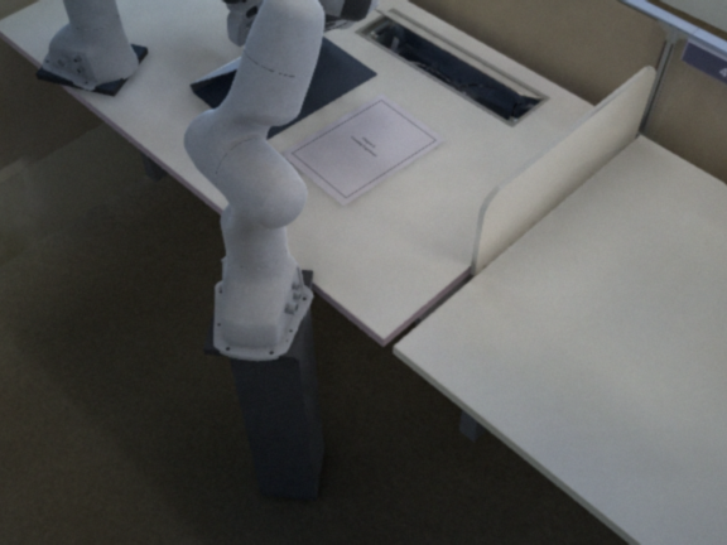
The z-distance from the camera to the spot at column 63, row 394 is 2.5 m.
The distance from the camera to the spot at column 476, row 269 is 1.8 m.
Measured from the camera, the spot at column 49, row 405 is 2.5 m away.
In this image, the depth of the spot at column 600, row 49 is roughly 2.0 m.
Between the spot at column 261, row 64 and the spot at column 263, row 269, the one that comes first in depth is the spot at column 261, row 64.
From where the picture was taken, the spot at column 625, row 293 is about 1.7 m away.
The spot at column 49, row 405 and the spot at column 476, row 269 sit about 1.3 m from each other.
